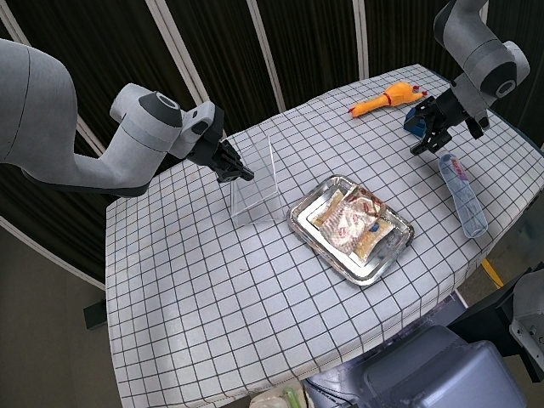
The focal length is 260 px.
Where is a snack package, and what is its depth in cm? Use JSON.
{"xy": [357, 207], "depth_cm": 52.3}
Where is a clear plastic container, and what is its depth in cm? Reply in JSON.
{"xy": [255, 207], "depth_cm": 58.3}
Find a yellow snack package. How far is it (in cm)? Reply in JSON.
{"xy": [369, 242], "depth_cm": 50.6}
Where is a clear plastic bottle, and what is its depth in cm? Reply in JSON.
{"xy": [466, 201], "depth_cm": 45.8}
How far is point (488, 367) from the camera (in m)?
0.285
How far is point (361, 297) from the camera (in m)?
0.466
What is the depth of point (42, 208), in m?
0.748
